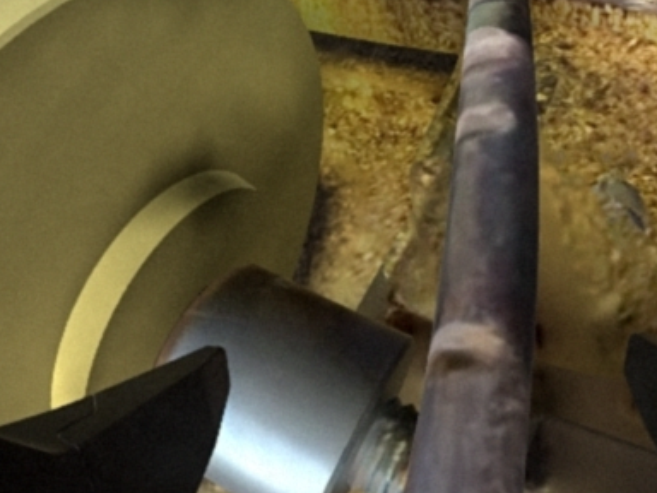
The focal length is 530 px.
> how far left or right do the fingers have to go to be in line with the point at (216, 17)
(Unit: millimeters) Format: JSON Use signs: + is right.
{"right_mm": -71}
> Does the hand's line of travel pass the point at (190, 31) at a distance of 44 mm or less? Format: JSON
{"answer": false}
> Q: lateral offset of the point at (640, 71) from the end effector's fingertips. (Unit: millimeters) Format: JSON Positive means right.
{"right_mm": 187}
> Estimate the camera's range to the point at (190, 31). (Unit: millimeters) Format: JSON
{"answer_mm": 168}
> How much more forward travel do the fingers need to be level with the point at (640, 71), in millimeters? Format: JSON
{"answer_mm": 273}
